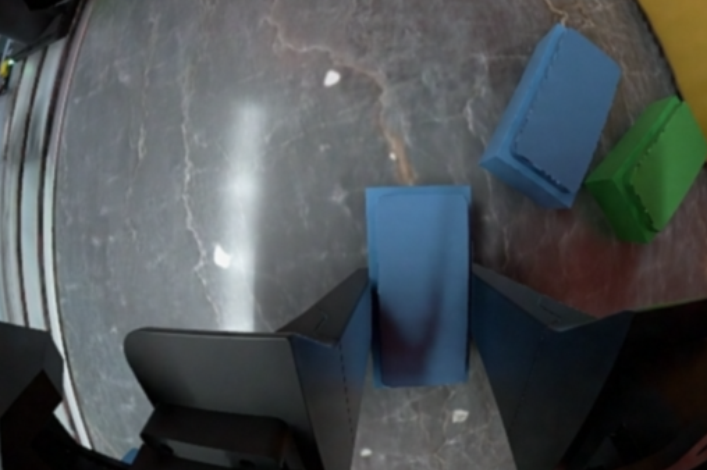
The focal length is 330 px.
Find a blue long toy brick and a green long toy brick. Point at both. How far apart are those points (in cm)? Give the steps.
Blue long toy brick: pixel (436, 221), depth ≈ 9.1 cm
Green long toy brick: pixel (670, 125), depth ≈ 8.5 cm
Offset across the image ≈ 10.8 cm
Depth offset = 9.1 - 8.5 = 0.6 cm
Straight-line distance = sqrt(offset across the image^2 + depth offset^2) = sqrt(10.8^2 + 0.6^2) = 10.8 cm
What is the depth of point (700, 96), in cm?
8.4
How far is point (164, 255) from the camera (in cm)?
12.0
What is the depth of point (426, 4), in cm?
10.6
